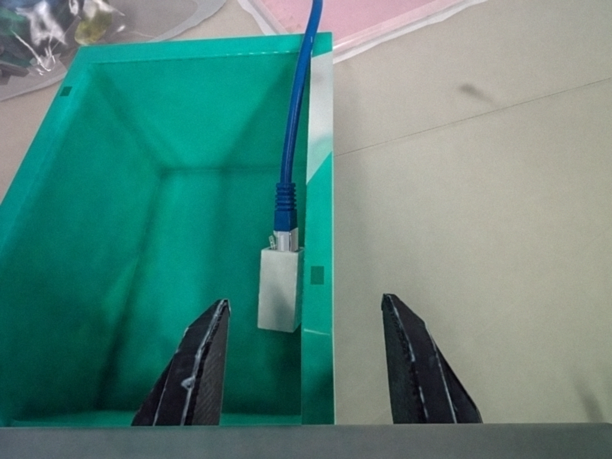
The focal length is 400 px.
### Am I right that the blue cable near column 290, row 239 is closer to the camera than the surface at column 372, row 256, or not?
yes

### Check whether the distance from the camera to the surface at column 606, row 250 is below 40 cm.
yes

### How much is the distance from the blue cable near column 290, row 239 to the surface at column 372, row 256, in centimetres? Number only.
5.6

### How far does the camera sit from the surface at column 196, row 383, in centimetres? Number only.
9.0

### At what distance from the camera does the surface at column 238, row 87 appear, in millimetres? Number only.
193

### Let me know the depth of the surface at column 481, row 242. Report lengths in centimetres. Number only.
20.7

